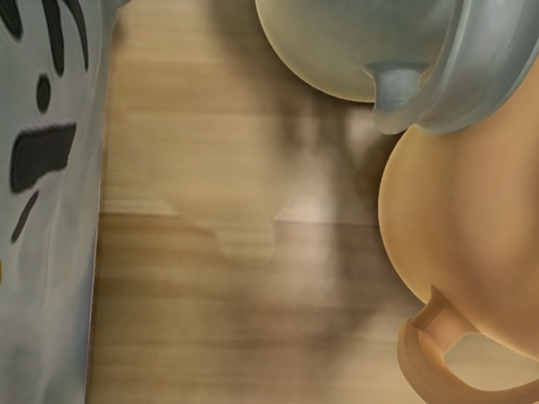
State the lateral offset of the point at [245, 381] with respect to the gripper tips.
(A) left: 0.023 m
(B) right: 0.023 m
(A) left: 0.023 m
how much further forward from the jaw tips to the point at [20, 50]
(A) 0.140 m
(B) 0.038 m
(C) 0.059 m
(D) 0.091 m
(D) 0.091 m
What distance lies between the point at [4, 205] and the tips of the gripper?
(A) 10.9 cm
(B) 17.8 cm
(A) 10.9 cm
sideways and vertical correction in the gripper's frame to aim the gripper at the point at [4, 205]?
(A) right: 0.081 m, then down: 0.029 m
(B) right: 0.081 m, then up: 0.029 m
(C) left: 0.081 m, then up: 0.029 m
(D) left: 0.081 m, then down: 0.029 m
(D) left: 0.081 m, then down: 0.029 m
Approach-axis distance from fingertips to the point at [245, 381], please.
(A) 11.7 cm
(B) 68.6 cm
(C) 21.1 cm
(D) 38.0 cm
(C) 21.1 cm
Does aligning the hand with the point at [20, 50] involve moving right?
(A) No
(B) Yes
(A) No
